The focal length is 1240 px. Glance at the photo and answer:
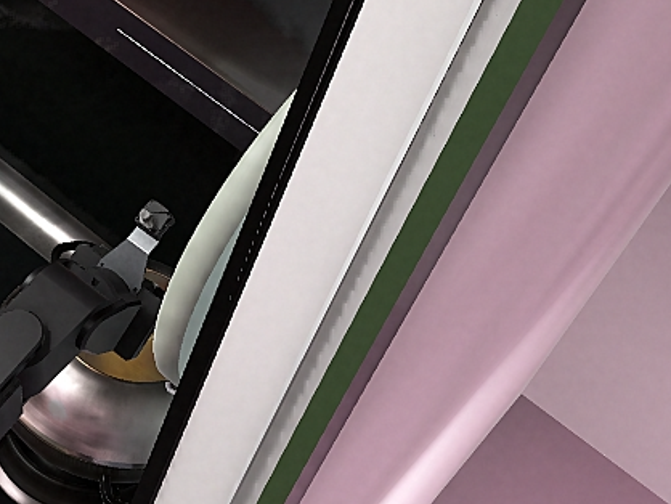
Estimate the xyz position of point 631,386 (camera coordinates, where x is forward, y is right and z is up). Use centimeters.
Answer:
(264.2, 61.9, -28.1)

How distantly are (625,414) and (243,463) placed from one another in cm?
202.3

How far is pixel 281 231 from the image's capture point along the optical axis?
678 mm

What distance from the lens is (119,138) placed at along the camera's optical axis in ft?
4.76

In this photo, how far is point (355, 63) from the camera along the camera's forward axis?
60.0 centimetres

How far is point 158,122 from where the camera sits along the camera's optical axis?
55.25 inches

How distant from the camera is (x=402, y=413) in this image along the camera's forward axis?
3.170 ft

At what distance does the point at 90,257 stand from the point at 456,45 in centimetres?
64.7

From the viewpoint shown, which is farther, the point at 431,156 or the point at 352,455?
the point at 352,455

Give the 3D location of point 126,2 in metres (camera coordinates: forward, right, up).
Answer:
(1.149, -0.195, 0.232)

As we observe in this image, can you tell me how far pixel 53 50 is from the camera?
1.44 m

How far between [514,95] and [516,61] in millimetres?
20

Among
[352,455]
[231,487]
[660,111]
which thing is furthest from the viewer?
[660,111]

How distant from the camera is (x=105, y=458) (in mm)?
1189

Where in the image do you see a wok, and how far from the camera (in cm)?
(44, 451), 120.1 cm

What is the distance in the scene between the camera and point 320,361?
0.71 m

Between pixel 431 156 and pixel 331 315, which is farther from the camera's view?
pixel 331 315

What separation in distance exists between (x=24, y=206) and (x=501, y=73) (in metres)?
1.17
